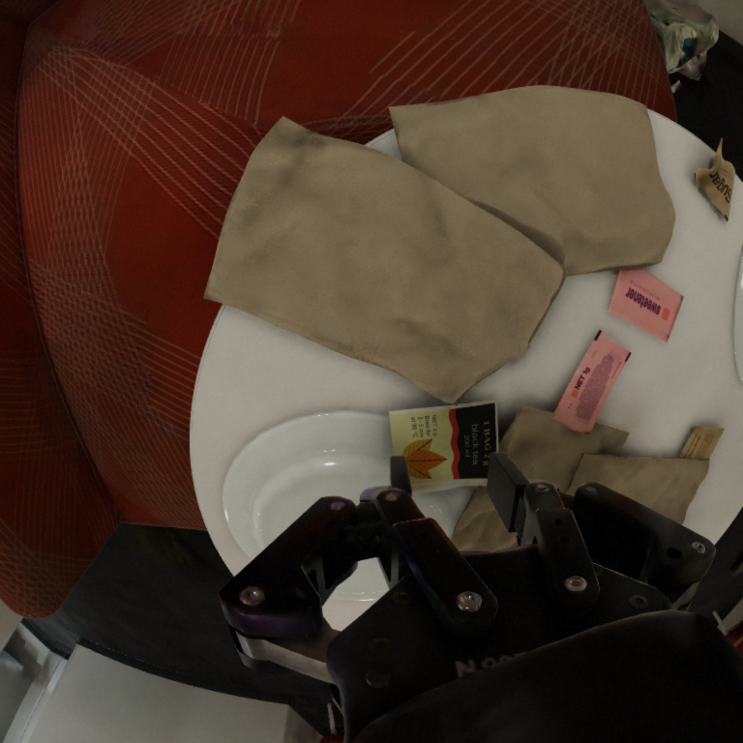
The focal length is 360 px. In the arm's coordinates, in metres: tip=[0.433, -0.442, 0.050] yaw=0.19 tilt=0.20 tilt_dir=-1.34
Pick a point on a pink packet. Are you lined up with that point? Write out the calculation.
Pink packet: pixel (574, 415)
Spot straight below the gripper: (435, 429)
Gap right in the image ≈ 0.090 m
Gap up in the image ≈ 0.003 m
Image right, in the arm's axes = (cos(yaw), sin(yaw)) = (cos(0.19), sin(0.19)) = (0.982, 0.189)
Image up, in the arm's axes = (-sin(yaw), cos(yaw)) = (-0.189, 0.982)
Move = gap right * image right + gap up * image up = 0.090 * (0.982, 0.189) + 0.003 * (-0.189, 0.982) = (0.088, 0.020) m
Target = tip + move = (0.433, -0.442) + (0.088, 0.020) = (0.521, -0.422) m
Length of the move = sqrt(0.088^2 + 0.020^2) = 0.090 m
Lined up (within 0.02 m)? 0.090 >= 0.02, so no
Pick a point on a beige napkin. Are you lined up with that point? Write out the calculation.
Beige napkin: pixel (426, 320)
Spot straight below the gripper: (435, 429)
Gap right in the image ≈ -0.008 m
Gap up in the image ≈ 0.062 m
Image right, in the arm's axes = (cos(yaw), sin(yaw)) = (cos(0.19), sin(0.19)) = (0.982, 0.189)
Image up, in the arm's axes = (-sin(yaw), cos(yaw)) = (-0.189, 0.982)
Move = gap right * image right + gap up * image up = -0.008 * (0.982, 0.189) + 0.062 * (-0.189, 0.982) = (-0.020, 0.059) m
Target = tip + move = (0.433, -0.442) + (-0.020, 0.059) = (0.413, -0.383) m
Length of the move = sqrt((-0.020)^2 + 0.059^2) = 0.062 m
Lined up (within 0.02 m)? 0.062 >= 0.02, so no
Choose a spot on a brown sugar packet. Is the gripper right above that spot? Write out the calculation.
Brown sugar packet: pixel (714, 187)
Spot straight below the gripper: (435, 429)
Gap right in the image ≈ 0.197 m
Gap up in the image ≈ 0.165 m
Image right, in the arm's axes = (cos(yaw), sin(yaw)) = (cos(0.19), sin(0.19)) = (0.982, 0.189)
Image up, in the arm's axes = (-sin(yaw), cos(yaw)) = (-0.189, 0.982)
Move = gap right * image right + gap up * image up = 0.197 * (0.982, 0.189) + 0.165 * (-0.189, 0.982) = (0.162, 0.199) m
Target = tip + move = (0.433, -0.442) + (0.162, 0.199) = (0.595, -0.243) m
Length of the move = sqrt(0.162^2 + 0.199^2) = 0.257 m
Lined up (within 0.02 m)? 0.257 >= 0.02, so no
